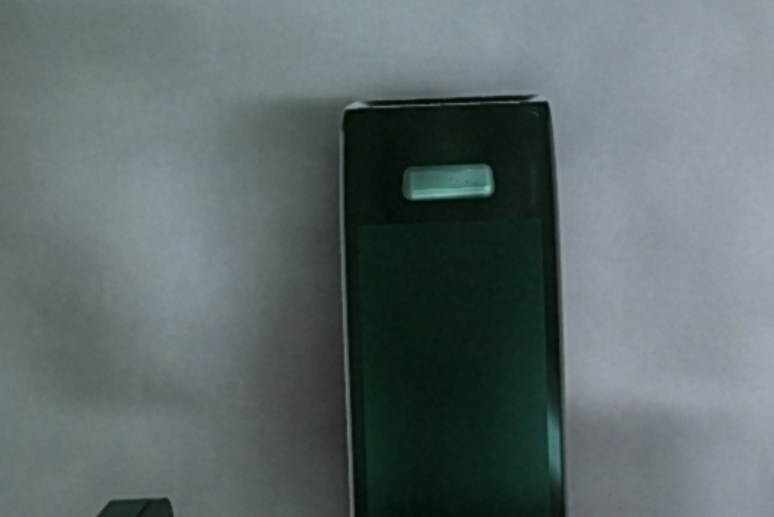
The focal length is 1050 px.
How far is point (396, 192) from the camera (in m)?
0.124
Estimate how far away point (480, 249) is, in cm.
12.3
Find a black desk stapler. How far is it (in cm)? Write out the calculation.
Location: (490, 330)
Edge pixels: (347, 409), (566, 406)
Size in pixels = sqrt((566 - 347)^2 + (409 - 406)^2) = 219 px
True size: about 2.5 cm
Depth = focal length * true size / size in pixels = 1050 * 2.5 / 219 = 12.0 cm
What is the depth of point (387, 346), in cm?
12.2
